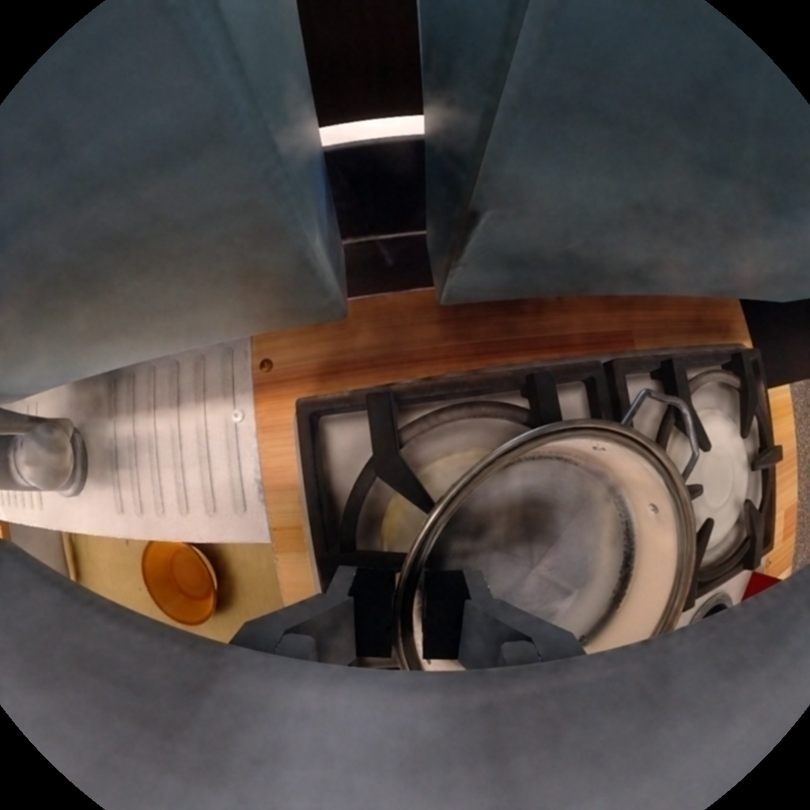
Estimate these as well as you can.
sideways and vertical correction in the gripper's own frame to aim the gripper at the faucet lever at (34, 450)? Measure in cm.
left: 18.5 centimetres; up: 2.7 centimetres

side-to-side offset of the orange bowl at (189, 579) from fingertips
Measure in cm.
left: 19.1 centimetres

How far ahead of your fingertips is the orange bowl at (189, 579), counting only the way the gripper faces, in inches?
5.7 inches

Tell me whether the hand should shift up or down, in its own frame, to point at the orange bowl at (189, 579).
down

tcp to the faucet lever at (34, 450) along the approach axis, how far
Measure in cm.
1.2 centimetres

